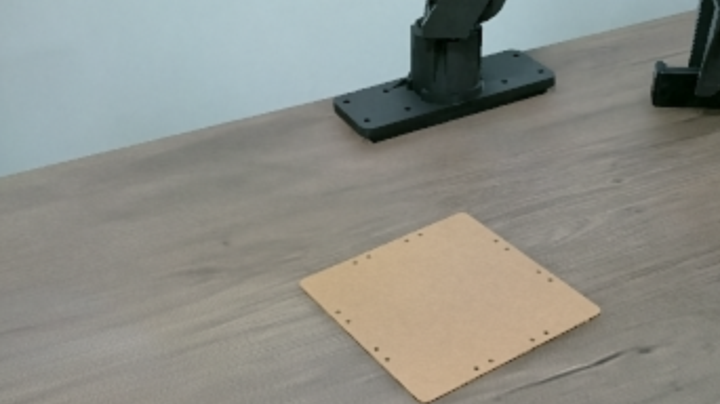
- How far does the camera sit from the tan board at column 497, row 301? In metres, please. Use a full sentence.
- In this image, the depth of the tan board at column 497, row 301 is roughly 0.658 m.
- Estimate the distance that separates the spot at column 283, row 173 and the tan board at column 497, row 301. In metres, please. Reply in plain English.
- Straight-line distance, the spot at column 283, row 173 to the tan board at column 497, row 301: 0.239 m.
- distance camera the spot at column 13, row 245
In metres, please. Use a full sentence.
- Relative to the camera, the spot at column 13, row 245 sits at a depth of 0.743 m.
- Can you tell how far the spot at column 283, row 173 is from the camera? In metres, please. Use a full sentence.
- The camera depth at the spot at column 283, row 173 is 0.814 m.
- distance the spot at column 687, row 171 and the spot at column 13, row 245
In metres, please. Use a full sentence.
- A straight line from the spot at column 687, row 171 to the spot at column 13, row 245 would be 0.531 m long.
- What is the distance between the camera and the spot at column 687, row 171? In metres, please. Use a full sentence.
- From the viewpoint of this photo, the spot at column 687, row 171 is 0.792 m away.
- Given the spot at column 409, row 339 and the spot at column 68, row 24, return the one farther from the camera. Use a full sentence.
- Checking the spot at column 409, row 339 against the spot at column 68, row 24, the farther from the camera turns out to be the spot at column 68, row 24.
